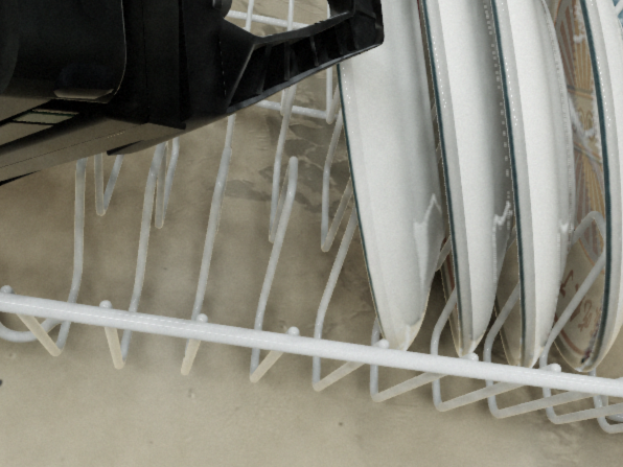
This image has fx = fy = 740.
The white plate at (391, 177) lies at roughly 220 mm from the camera.
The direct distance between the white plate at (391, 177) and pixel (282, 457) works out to 137 mm.
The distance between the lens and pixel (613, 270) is 233 mm.
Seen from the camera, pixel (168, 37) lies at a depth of 96 mm.
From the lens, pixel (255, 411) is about 310 mm away.
